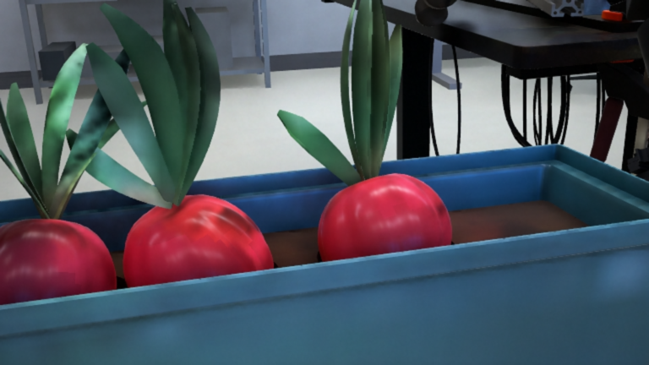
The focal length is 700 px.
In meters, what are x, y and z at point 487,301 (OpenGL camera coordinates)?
(0.052, -0.038, -0.225)

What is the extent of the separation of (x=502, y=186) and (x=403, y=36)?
5.243ft

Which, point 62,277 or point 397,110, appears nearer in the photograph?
point 62,277

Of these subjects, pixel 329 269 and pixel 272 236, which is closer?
pixel 329 269

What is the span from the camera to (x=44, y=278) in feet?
0.701

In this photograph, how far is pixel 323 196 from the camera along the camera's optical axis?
0.969 ft

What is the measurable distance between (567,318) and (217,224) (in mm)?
121

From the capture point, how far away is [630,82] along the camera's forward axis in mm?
820

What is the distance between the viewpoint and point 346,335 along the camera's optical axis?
0.217m

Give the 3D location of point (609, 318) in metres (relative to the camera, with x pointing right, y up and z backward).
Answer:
(0.097, -0.047, -0.239)

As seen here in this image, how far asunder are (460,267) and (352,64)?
90 millimetres

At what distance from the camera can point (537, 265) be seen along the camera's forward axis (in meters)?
0.225

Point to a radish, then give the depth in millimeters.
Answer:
(55, 248), 219 millimeters

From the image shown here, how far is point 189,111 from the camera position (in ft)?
0.778

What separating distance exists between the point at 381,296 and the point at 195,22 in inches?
4.14

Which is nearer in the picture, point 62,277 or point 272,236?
point 62,277

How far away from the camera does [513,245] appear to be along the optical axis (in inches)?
8.50

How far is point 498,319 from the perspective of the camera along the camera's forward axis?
0.749 ft
